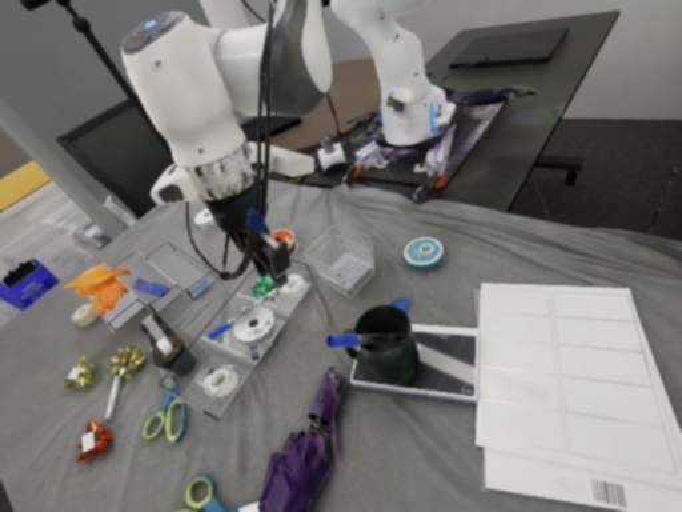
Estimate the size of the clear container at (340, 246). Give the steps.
Real size ~ 10.7 cm
Opposite edges: (320, 267), (357, 230)
Size in the image = sqrt((357 - 320)**2 + (267 - 230)**2) = 52 px
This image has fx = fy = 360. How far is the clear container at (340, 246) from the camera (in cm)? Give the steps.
Depth = focal length * real size / size in the image = 360 * 10.7 / 52 = 74.1 cm
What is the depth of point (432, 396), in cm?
54.2
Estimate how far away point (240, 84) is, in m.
0.405
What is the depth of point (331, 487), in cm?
50.0
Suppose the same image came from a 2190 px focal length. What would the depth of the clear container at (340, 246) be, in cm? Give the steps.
Depth = focal length * real size / size in the image = 2190 * 10.7 / 52 = 450.6 cm
